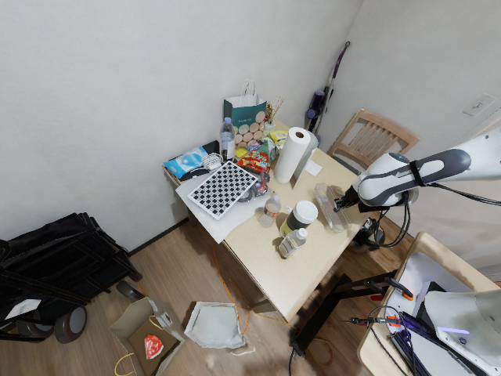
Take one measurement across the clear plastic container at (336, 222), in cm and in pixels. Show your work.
Real size ~ 25.2 cm
Endpoints: (318, 183), (343, 230)
Apparent size = sqrt((343 - 318)**2 + (230 - 183)**2) = 53 px
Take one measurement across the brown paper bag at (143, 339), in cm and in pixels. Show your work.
Real size ~ 35.5 cm
Endpoints: (119, 318), (169, 362)
Apparent size = sqrt((169 - 119)**2 + (362 - 318)**2) = 67 px
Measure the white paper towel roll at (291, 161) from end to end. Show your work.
Real size ~ 29.6 cm
Endpoints: (281, 182), (307, 130)
Apparent size = sqrt((307 - 281)**2 + (182 - 130)**2) = 58 px
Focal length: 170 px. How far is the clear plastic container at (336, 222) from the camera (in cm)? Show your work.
Depth = focal length * real size / apparent size = 170 * 25.2 / 53 = 80.8 cm
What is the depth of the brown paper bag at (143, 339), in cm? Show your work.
Depth = focal length * real size / apparent size = 170 * 35.5 / 67 = 90.1 cm
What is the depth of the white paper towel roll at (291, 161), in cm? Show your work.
Depth = focal length * real size / apparent size = 170 * 29.6 / 58 = 86.8 cm
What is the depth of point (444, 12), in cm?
95.9
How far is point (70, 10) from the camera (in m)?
0.443
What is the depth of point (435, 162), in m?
0.414
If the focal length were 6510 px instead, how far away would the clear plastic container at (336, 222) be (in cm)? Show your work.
Depth = focal length * real size / apparent size = 6510 * 25.2 / 53 = 3095.3 cm
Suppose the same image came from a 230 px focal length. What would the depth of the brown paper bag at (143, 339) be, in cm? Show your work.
Depth = focal length * real size / apparent size = 230 * 35.5 / 67 = 121.9 cm
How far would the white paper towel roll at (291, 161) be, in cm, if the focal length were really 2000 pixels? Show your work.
Depth = focal length * real size / apparent size = 2000 * 29.6 / 58 = 1020.7 cm
